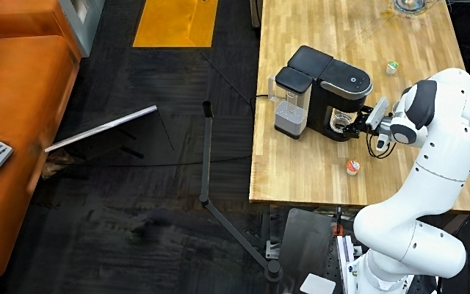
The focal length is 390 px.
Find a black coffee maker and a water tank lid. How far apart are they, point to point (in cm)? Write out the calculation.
Black coffee maker: pixel (349, 90), depth ≈ 133.0 cm
Water tank lid: pixel (297, 82), depth ≈ 136.2 cm
Gap in the image plane ≈ 17.1 cm
Depth gap = 136.2 − 133.0 = 3.2 cm
Distance = √(gap in the image plane² + depth gap²) = √(17.1² + 3.2²) = 17.4 cm
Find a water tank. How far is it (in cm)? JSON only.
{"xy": [284, 110], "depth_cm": 148.5}
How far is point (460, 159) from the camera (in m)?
0.823
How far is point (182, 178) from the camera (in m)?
2.384
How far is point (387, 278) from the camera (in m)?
1.069
